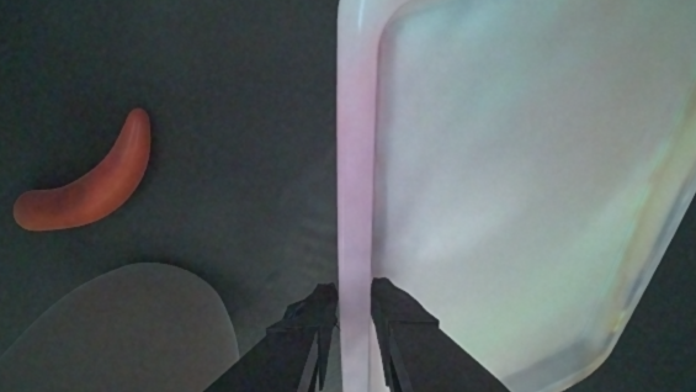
<question>Nearer to camera: the red chile located at <57, 206>, or the spot at pixel <142, 360>? Use a full sentence.</question>
<answer>Between the spot at pixel <142, 360> and the red chile located at <57, 206>, the nearer to the camera turns out to be the spot at pixel <142, 360>.</answer>
<question>The spot at pixel <260, 388>: less than 5cm from camera? Answer yes or no.</question>
<answer>no</answer>
<question>For this image, determine the depth of the spot at pixel <674, 115>. Give it in centimetres. Roughly is fine. Use a full sentence.</question>
<answer>The spot at pixel <674, 115> appears at a camera distance of 17cm.</answer>
<question>Identify whichever of the spot at pixel <355, 62> and the spot at pixel <460, 216> lies farther from the camera. Use a full sentence.</question>
<answer>Ranking the spot at pixel <355, 62> and the spot at pixel <460, 216> by depth, the farther comes out as the spot at pixel <460, 216>.</answer>
